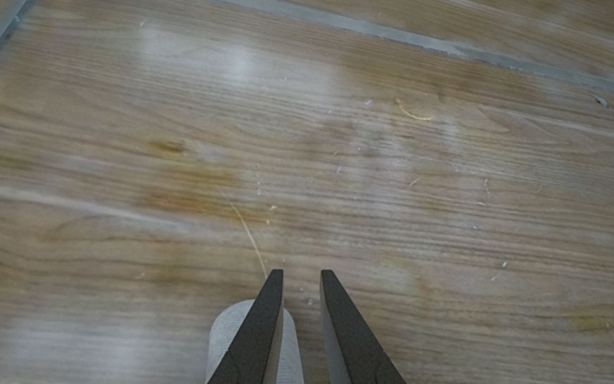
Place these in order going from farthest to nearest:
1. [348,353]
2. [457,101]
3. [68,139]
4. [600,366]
[457,101] → [600,366] → [68,139] → [348,353]

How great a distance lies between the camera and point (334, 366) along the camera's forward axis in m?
0.084

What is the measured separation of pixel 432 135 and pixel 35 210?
1.069 ft

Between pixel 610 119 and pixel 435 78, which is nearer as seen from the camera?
pixel 435 78

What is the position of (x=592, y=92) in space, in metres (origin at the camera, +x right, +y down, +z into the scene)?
(0.342, -0.120, 0.371)

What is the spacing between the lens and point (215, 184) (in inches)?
8.75

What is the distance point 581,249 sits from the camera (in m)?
0.275

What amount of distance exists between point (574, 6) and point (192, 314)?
63.2cm

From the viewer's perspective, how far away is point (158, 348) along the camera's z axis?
175 mm

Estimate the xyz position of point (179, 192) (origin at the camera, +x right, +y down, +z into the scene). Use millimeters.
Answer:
(-96, 0, 214)

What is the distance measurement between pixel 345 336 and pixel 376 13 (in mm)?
368

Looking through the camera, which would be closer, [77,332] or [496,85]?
[77,332]

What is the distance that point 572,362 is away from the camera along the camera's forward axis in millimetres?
232

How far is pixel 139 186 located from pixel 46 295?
8.5 cm

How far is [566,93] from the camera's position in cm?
36.0

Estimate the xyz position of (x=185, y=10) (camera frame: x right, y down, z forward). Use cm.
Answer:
(-12.1, -17.9, 28.3)

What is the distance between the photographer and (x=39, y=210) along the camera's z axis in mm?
188

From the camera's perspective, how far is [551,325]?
240mm

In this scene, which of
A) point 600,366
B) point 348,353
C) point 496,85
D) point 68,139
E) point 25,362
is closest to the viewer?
point 348,353

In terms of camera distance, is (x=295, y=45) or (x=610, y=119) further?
(x=610, y=119)

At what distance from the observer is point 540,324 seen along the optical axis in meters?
0.238

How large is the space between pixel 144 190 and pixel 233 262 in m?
0.084

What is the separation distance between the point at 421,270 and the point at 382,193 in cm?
6.7
